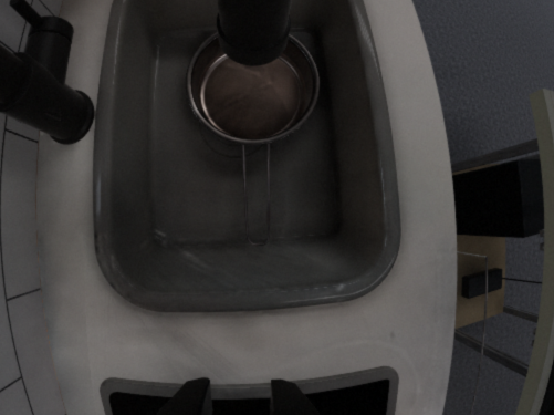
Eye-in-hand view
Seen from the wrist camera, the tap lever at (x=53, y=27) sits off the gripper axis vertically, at 19cm up.
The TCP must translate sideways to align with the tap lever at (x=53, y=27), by 11cm to the left.
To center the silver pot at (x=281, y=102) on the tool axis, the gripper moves 3cm to the right and 16cm up.
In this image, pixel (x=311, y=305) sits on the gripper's right.
